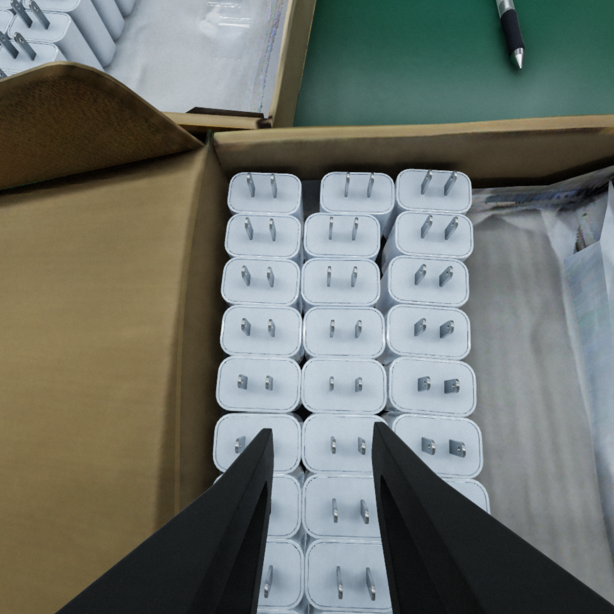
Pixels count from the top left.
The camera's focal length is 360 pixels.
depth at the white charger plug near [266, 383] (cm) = 16.1
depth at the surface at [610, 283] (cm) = 20.5
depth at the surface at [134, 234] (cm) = 18.9
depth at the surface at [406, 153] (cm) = 20.4
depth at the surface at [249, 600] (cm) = 8.2
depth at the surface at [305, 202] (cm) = 24.2
